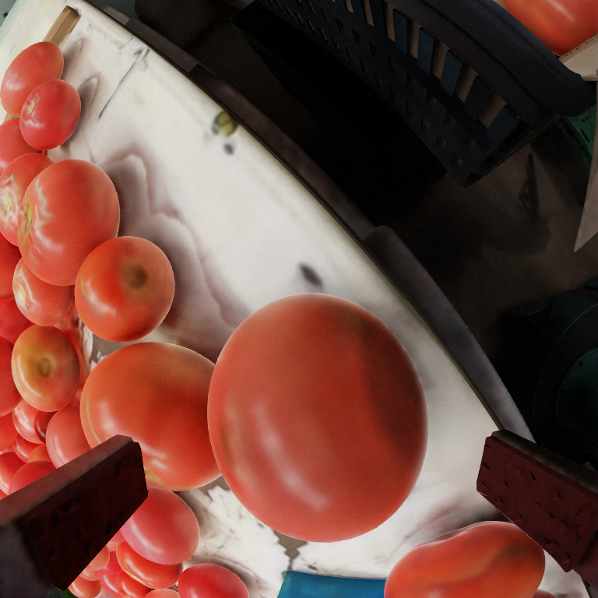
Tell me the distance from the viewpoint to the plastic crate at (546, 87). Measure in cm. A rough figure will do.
The camera is 8 centimetres from the plastic crate at (546, 87).
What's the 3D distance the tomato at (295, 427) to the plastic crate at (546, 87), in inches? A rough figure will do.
Roughly 7 inches in a straight line.
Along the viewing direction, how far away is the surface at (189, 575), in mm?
That's 197 millimetres.
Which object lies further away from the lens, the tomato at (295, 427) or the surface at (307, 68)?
The surface at (307, 68) is the farther one.
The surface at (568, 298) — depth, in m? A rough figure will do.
Looks like 0.62 metres.
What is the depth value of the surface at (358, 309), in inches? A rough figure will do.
4 inches, roughly.
